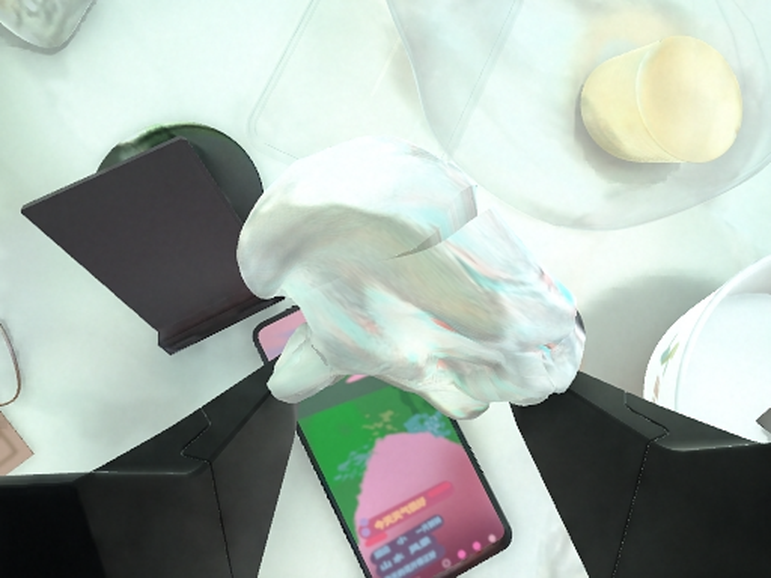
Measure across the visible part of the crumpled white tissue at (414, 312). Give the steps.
Physical span: about 7.7 cm
Opposite edges: (373, 135), (438, 410)
Span in the image = sqrt((438 - 373)^2 + (410 - 135)^2) = 283 px
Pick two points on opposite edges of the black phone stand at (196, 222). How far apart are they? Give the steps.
Physical span: about 9.6 cm
Opposite edges: (103, 285), (261, 180)
Span in the image = sqrt((261 - 103)^2 + (285 - 180)^2) = 190 px
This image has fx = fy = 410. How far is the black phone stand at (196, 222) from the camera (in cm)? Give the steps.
Depth = focal length * physical span / span in the image = 410 * 9.6 / 190 = 20.7 cm
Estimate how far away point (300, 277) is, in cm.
10.0
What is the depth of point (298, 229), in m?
0.106
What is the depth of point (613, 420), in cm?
6.9
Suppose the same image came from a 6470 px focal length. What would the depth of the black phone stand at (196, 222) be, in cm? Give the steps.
Depth = focal length * physical span / span in the image = 6470 * 9.6 / 190 = 326.9 cm
